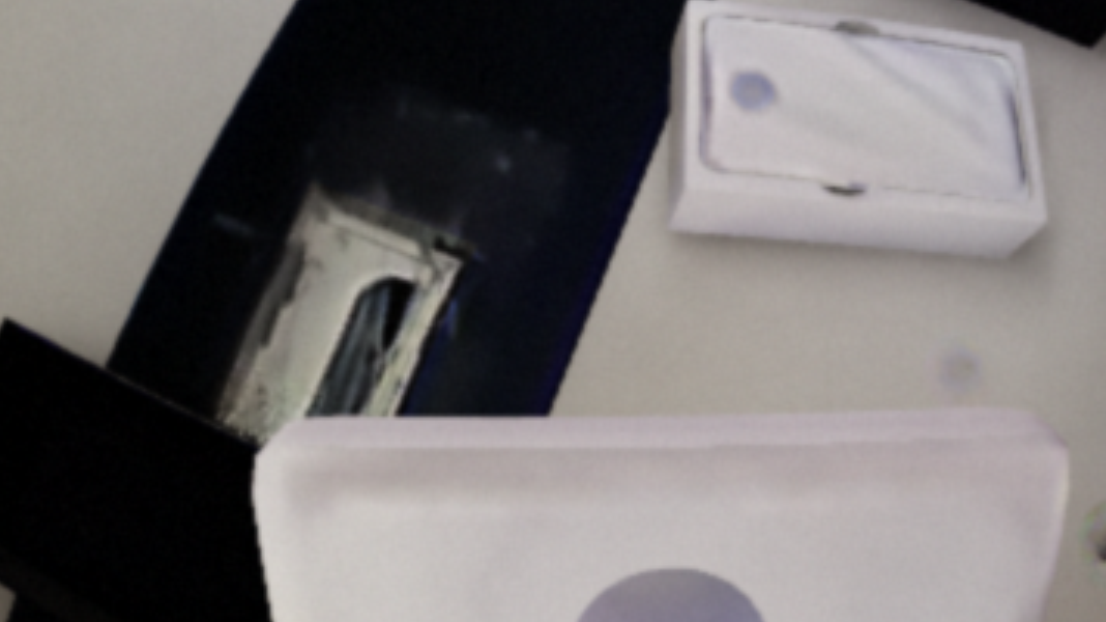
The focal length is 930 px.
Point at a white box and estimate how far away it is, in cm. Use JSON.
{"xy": [824, 213], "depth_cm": 39.2}
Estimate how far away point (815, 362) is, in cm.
40.8
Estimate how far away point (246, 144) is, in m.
0.418
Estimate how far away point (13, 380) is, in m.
0.358
